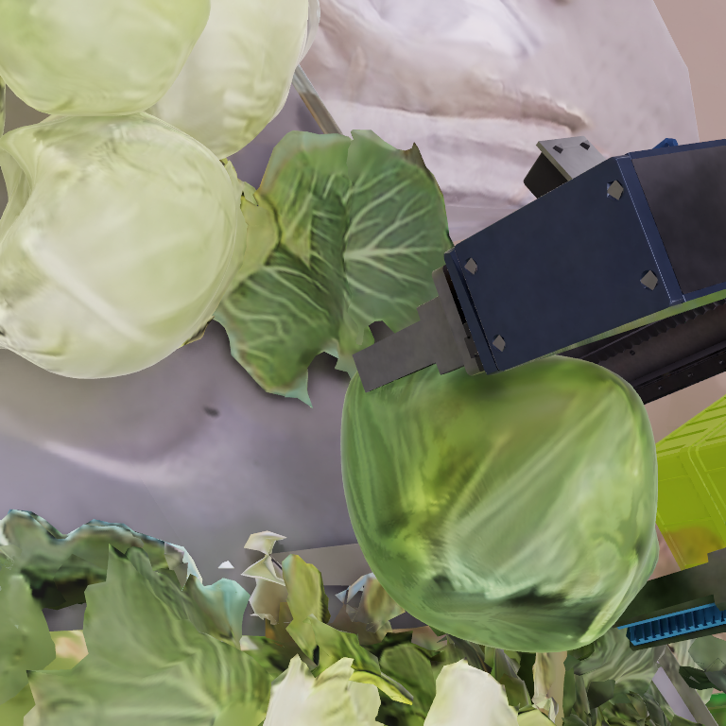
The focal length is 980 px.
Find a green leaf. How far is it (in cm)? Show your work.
Pixel: (369, 247)
Edges: (297, 397), (373, 131)
Span in pixels = √((373 - 297)² + (397 - 131)²) = 277 px
Physical span ≈ 17.4 cm
Distance = focal length · physical span / span in pixels = 980 · 17.4 / 277 = 61.6 cm
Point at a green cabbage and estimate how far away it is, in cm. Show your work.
Pixel: (554, 527)
Edges: (350, 519), (657, 495)
Span in pixels = √((657 - 350)² + (519 - 495)²) = 308 px
Physical span ≈ 12.4 cm
Distance = focal length · physical span / span in pixels = 980 · 12.4 / 308 = 39.5 cm
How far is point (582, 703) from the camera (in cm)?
57.4
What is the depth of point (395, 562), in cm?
38.3
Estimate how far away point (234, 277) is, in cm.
56.4
